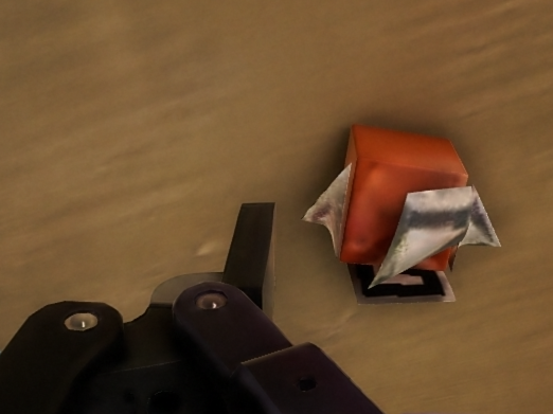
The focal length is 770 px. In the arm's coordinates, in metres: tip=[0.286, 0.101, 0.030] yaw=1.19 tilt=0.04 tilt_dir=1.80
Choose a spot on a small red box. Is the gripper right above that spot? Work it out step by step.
Small red box: at (410, 180)
Going straight down, the gripper lands at: (426, 212)
Error right in the image ≈ -0.003 m
Error up in the image ≈ 0.004 m
Image right, in the arm's axes = (cos(yaw), sin(yaw)) = (cos(1.19), sin(1.19)) = (0.372, 0.928)
Image up, in the arm's axes = (-sin(yaw), cos(yaw)) = (-0.928, 0.372)
Move = error right × image right + error up × image up = -0.003 × (0.372, 0.928) + 0.004 × (-0.928, 0.372) = (-0.005, -0.001) m
New position = tip + move = (0.286, 0.101) + (-0.005, -0.001) = (0.281, 0.100) m
Length of the move = √((-0.005)² + (-0.001)²) = 0.005 m
Lined up (within 0.02 m)? 0.005 < 0.02, so yes
